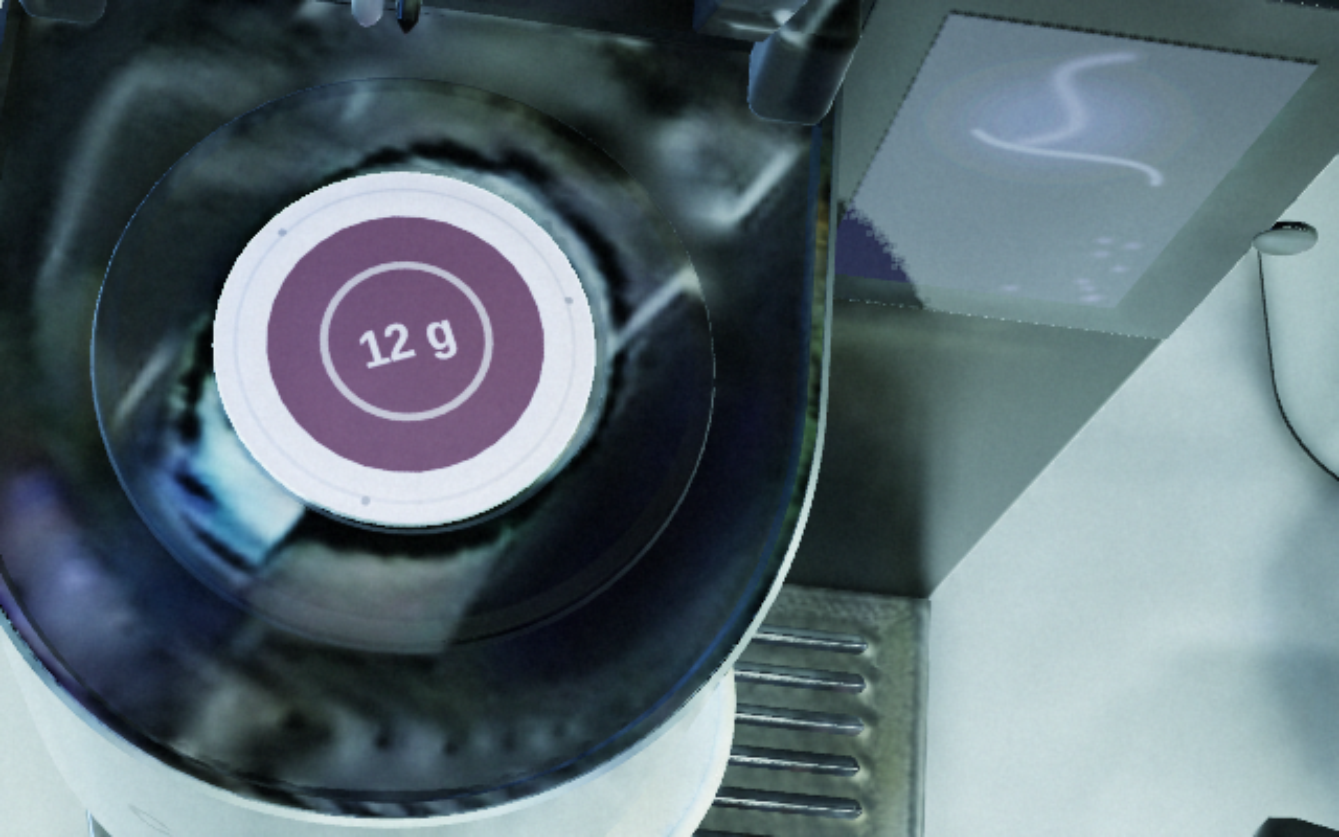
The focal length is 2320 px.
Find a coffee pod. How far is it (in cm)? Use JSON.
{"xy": [429, 381], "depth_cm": 30.8}
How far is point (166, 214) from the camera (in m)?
0.318
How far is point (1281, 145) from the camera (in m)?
0.357
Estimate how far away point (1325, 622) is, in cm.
64.5
